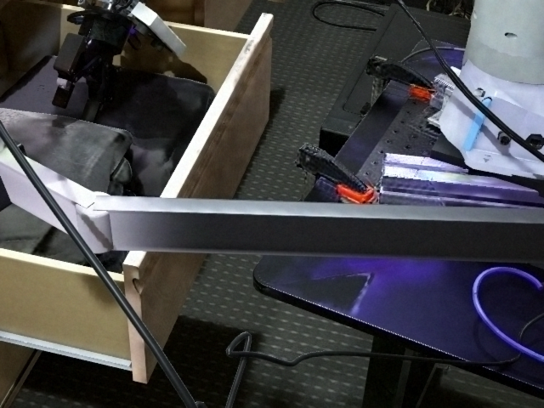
- depth at the spot at pixel (450, 403): 6 feet
- the spot at pixel (334, 161) camera range: 4 feet
- estimated depth of the spot at pixel (183, 39): 5 feet
- viewer distance to the spot at pixel (256, 65): 5 feet
- the spot at pixel (134, 8) distance from viewpoint: 4 feet
